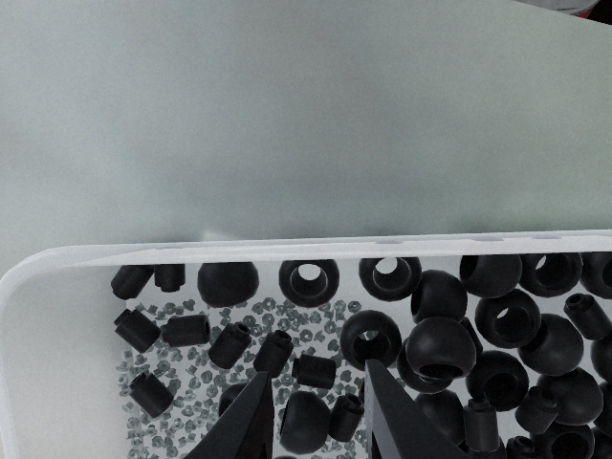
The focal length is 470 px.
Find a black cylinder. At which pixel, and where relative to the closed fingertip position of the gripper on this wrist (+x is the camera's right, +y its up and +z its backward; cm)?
[280, 346], offset (-1.0, 0.2, -2.7)

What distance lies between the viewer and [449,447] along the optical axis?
0.065 m

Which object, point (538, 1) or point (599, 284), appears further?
point (538, 1)

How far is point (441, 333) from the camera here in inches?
4.59

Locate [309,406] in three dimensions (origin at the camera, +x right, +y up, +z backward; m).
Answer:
(0.001, -0.051, -0.133)

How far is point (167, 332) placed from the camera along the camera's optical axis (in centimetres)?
13.4

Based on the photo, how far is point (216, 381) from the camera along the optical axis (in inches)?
5.80

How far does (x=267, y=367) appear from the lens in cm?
13.5

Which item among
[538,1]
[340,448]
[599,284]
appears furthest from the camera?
[538,1]

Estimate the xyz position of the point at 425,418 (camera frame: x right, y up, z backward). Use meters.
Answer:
(0.019, -0.030, -0.074)

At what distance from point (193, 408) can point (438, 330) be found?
8.3cm

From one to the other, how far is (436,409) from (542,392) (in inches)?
1.17

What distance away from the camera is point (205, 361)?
0.147 meters

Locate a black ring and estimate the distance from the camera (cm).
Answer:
[301,298], 13.1 cm

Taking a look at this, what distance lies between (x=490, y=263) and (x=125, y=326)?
103 millimetres

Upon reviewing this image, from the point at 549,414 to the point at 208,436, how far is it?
0.098 metres

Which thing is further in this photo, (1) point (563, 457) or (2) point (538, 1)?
(2) point (538, 1)

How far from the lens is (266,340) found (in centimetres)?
13.6

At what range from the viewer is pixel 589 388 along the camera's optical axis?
131mm
